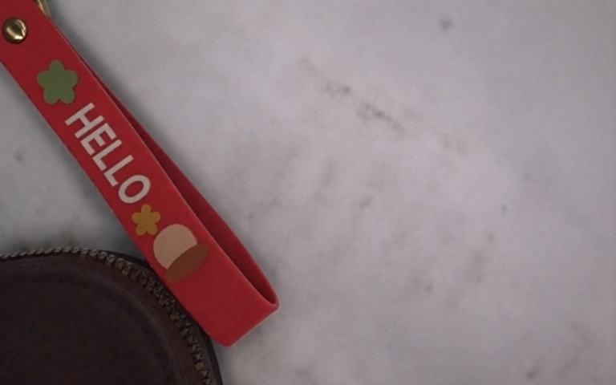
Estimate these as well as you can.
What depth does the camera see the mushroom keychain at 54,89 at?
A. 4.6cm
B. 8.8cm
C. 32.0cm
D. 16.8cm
D
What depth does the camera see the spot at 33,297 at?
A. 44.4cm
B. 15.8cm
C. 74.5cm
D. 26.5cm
B
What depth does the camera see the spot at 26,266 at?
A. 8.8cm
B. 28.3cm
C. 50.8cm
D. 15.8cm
D
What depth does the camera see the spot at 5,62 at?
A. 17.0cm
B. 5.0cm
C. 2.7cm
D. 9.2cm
A
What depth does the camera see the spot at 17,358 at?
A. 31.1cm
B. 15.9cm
B
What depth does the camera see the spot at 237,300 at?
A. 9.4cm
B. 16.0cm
B
